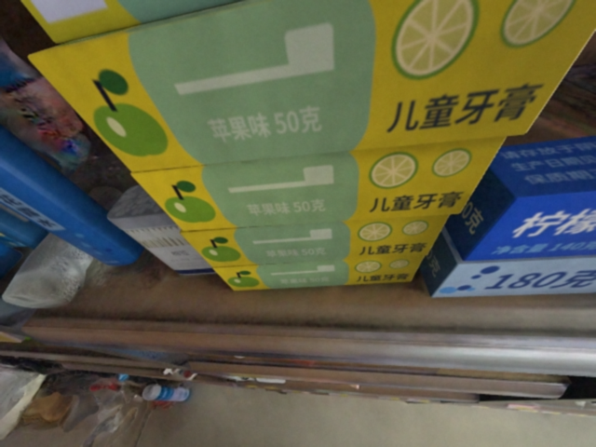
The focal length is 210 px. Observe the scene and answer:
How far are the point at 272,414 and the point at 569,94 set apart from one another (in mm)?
1578

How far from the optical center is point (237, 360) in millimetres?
399

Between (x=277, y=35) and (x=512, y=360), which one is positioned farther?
(x=512, y=360)

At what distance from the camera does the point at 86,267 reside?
0.726ft

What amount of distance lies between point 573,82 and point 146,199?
560 mm

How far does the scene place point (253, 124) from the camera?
0.071 meters

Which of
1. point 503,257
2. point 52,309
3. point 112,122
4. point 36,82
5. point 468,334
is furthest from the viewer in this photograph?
point 36,82

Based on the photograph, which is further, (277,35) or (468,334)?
(468,334)

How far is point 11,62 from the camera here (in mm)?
239

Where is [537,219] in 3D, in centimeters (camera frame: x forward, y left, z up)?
(9.1, -10.2, 0.2)

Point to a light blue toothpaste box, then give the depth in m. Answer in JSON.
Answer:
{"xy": [446, 271], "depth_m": 0.131}

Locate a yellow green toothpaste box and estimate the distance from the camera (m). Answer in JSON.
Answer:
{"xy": [275, 250], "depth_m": 0.135}

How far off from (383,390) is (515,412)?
105.6cm

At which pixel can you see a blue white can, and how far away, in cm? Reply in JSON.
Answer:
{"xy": [176, 395], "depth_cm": 118.4}

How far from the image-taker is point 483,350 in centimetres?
13.5

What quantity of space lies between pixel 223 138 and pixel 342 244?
8.4 centimetres

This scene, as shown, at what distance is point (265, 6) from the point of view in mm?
49

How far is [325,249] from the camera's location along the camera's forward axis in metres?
0.131

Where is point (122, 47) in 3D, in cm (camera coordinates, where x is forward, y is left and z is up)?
(5.8, 4.7, 4.7)

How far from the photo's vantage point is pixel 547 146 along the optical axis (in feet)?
0.318
